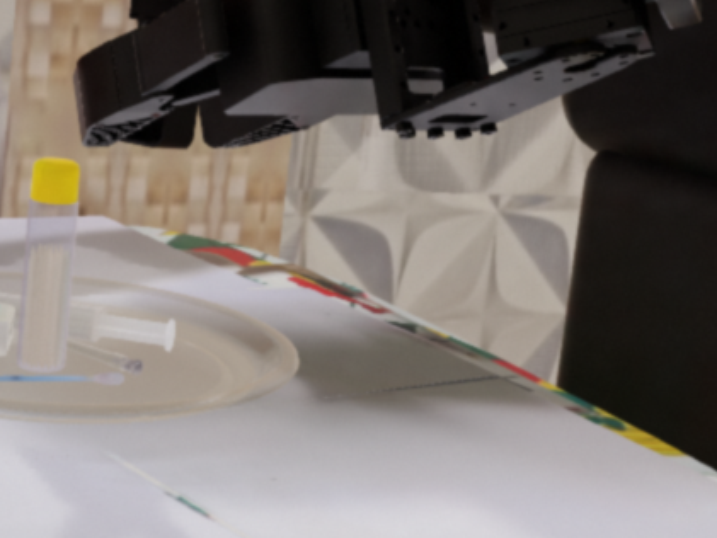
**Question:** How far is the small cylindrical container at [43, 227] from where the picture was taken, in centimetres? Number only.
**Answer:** 80

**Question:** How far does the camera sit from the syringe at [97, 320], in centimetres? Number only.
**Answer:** 87

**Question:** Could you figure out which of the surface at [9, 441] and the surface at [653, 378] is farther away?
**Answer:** surface at [653, 378]

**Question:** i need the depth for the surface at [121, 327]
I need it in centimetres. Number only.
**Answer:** 88

